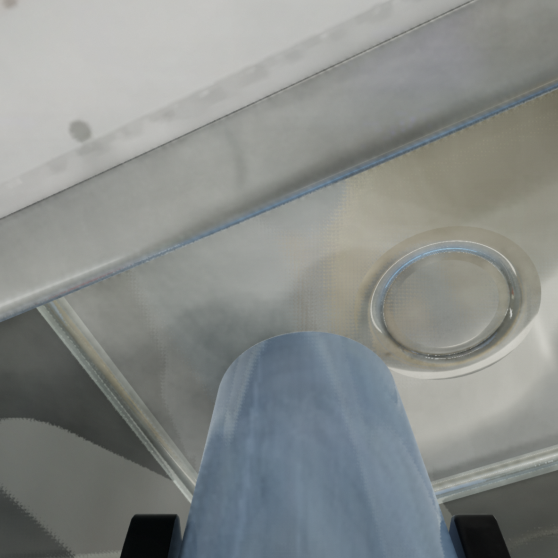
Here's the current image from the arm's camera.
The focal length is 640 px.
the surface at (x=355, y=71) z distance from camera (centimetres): 8.6
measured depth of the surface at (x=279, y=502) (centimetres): 8.8
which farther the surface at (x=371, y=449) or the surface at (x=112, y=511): surface at (x=112, y=511)
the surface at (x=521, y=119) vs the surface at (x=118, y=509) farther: surface at (x=118, y=509)
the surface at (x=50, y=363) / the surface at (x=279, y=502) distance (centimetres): 11.4
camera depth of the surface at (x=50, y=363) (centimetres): 18.2
